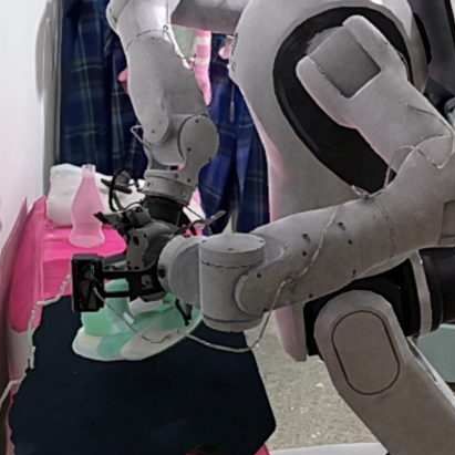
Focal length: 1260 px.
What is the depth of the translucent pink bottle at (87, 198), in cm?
241.2
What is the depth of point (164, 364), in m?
1.97
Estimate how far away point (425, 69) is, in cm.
194.3
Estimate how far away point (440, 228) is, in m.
1.51
